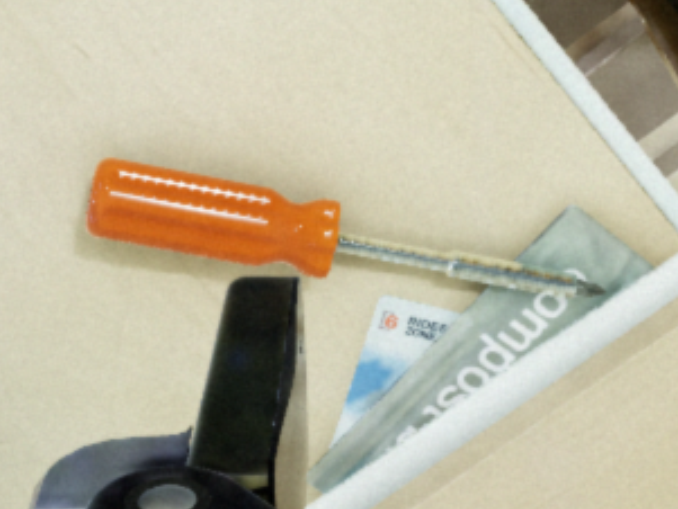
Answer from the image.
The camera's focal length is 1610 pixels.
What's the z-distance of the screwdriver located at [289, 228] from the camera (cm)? Roughly 55.9 cm
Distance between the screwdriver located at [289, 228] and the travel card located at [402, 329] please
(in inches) Roughly 2.8 in
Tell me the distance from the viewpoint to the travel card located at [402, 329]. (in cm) Roughly 60.3 cm
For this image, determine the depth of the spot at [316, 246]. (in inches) Roughly 22.0 in
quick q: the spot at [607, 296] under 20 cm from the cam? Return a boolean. False
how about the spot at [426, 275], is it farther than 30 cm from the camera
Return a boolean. True
